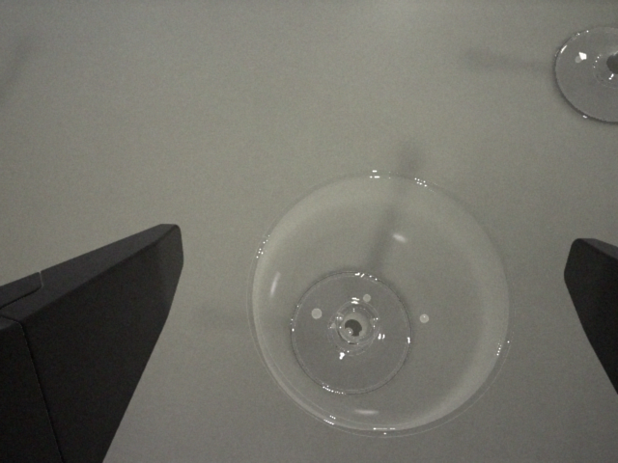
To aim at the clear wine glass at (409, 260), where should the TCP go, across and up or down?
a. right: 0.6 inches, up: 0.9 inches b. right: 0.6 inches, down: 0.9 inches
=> b
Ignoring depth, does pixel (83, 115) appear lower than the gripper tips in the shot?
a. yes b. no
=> b
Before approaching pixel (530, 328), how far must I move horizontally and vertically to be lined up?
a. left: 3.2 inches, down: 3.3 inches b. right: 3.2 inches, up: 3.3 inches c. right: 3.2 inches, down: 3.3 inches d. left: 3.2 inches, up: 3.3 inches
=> c
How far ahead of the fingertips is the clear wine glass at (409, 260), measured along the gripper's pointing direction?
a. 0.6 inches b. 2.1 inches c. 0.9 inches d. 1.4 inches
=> d
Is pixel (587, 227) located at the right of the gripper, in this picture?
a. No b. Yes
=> b
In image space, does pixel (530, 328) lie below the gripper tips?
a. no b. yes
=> b
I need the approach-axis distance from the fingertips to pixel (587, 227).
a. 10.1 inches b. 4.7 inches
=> b
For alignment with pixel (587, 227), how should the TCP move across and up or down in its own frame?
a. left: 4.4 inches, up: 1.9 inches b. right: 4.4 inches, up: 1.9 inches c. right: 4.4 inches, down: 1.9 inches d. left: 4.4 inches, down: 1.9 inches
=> c
